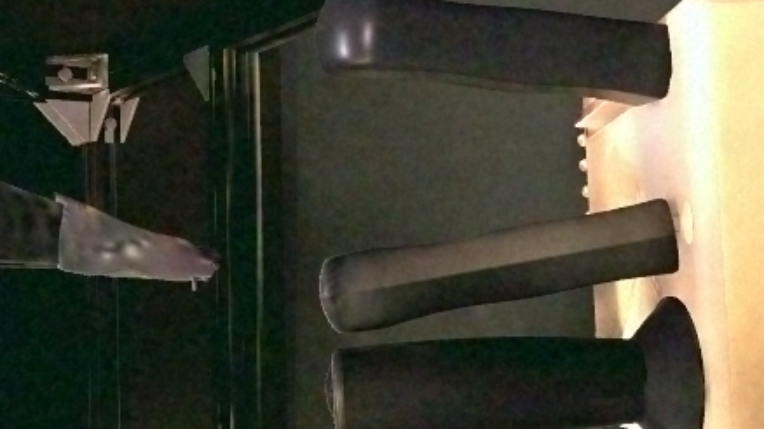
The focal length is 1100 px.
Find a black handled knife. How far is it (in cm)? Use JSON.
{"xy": [429, 35], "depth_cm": 16.6}
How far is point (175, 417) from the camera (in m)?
0.612
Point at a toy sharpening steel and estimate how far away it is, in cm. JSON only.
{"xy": [442, 388], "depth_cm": 16.5}
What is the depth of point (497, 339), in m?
0.171
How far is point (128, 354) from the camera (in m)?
0.662
